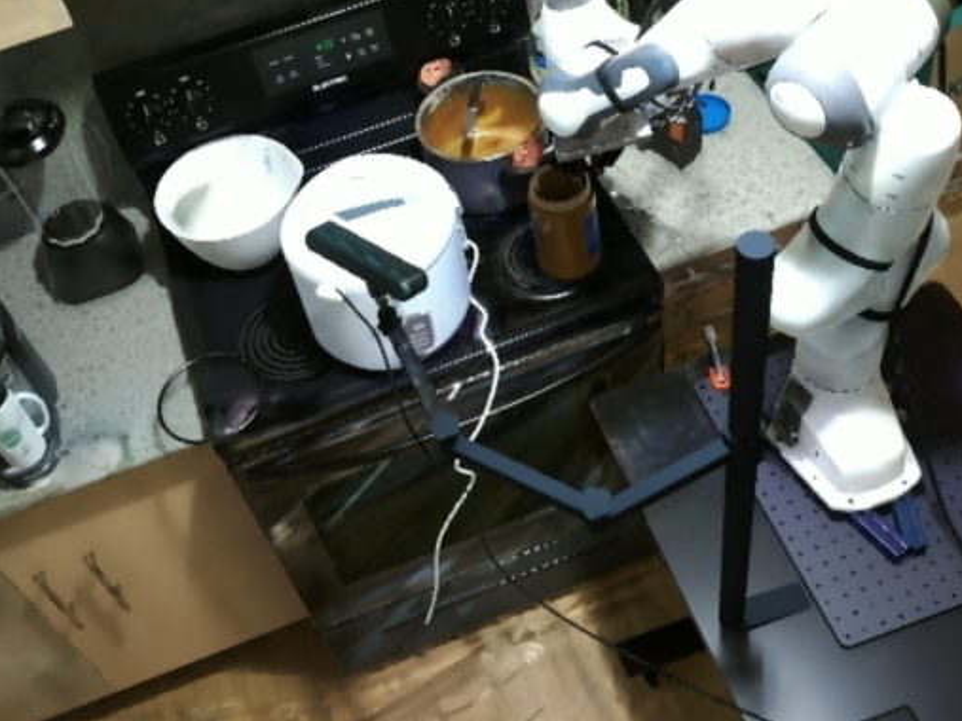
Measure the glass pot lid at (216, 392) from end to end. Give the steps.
Physical size ≈ 17.5 cm
Edges: (172, 437), (250, 359)
Apparent size = √((250 − 172)² + (437 − 359)²) = 110 px
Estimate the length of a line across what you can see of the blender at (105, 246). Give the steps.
Physical size ≈ 17.4 cm
Edges: (47, 268), (138, 235)
Apparent size = √((138 − 47)² + (268 − 235)²) = 97 px
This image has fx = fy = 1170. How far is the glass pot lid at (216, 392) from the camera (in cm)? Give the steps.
Depth = focal length × physical size ÷ apparent size = 1170 × 17.5 ÷ 110 = 186.1 cm
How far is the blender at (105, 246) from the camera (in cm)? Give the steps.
Depth = focal length × physical size ÷ apparent size = 1170 × 17.4 ÷ 97 = 209.9 cm
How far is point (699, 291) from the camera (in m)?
2.116
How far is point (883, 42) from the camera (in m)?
1.149
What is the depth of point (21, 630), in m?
2.165
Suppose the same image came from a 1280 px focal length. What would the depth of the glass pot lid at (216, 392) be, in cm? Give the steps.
Depth = focal length × physical size ÷ apparent size = 1280 × 17.5 ÷ 110 = 203.6 cm
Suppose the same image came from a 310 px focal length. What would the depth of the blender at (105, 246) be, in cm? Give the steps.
Depth = focal length × physical size ÷ apparent size = 310 × 17.4 ÷ 97 = 55.6 cm
